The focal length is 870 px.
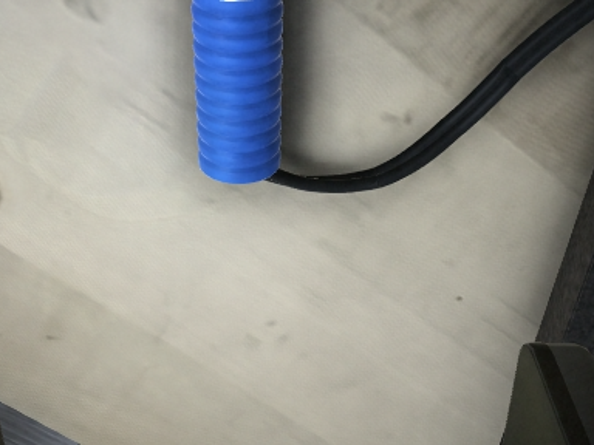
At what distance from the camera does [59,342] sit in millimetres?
214

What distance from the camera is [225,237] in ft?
0.648

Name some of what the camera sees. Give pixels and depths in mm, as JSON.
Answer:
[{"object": "blue soldering iron", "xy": [243, 78], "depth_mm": 157}]

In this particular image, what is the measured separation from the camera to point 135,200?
0.192 metres

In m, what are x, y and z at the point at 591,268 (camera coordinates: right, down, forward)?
(0.061, 0.009, 0.182)

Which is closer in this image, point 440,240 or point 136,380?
point 440,240

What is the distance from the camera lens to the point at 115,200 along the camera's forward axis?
0.631 feet

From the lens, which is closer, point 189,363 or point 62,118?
point 62,118

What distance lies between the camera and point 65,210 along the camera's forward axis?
0.636 ft

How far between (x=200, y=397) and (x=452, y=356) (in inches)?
2.54

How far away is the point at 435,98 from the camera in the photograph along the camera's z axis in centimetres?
17.9

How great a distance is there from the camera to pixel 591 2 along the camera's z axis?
0.158m

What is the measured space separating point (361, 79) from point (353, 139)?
0.014m

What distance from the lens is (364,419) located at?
0.227 meters

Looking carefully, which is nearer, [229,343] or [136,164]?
[136,164]

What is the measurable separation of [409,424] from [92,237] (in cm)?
9.5

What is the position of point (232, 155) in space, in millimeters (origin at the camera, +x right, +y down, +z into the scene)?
(-12, -13, 167)

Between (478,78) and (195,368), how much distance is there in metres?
0.099
